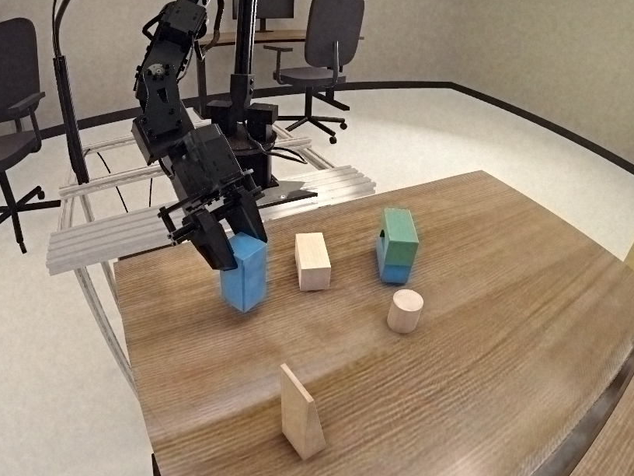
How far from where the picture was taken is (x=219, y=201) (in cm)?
51.0

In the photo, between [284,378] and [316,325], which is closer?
[284,378]

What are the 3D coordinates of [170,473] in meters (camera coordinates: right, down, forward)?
(-0.101, 0.164, 0.213)

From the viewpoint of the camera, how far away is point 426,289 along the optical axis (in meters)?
0.39

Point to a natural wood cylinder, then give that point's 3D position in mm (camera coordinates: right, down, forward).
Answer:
(398, 314), at (73, 68, 326)

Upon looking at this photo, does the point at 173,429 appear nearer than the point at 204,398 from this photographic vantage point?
Yes

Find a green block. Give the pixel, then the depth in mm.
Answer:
(402,250), 359 mm

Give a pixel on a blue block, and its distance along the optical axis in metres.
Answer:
(235,285), 0.310 metres

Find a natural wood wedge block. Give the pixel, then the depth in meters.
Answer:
[302,434], 0.208 meters

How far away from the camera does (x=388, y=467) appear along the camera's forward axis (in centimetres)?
22.9

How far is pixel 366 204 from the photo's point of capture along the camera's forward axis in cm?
52.9

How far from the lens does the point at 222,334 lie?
32.4 centimetres

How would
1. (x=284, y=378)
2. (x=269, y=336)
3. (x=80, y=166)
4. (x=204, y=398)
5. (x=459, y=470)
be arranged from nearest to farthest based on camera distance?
1. (x=284, y=378)
2. (x=459, y=470)
3. (x=204, y=398)
4. (x=269, y=336)
5. (x=80, y=166)

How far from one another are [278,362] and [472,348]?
0.588 ft

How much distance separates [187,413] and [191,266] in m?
0.18

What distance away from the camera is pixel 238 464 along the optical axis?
0.23m

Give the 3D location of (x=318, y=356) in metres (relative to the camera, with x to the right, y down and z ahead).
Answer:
(0.001, 0.102, 0.311)

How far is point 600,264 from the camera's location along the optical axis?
0.44 m

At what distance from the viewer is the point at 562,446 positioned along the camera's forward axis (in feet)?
0.73

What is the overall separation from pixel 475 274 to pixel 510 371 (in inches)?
5.40

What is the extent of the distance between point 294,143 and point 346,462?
0.61 meters
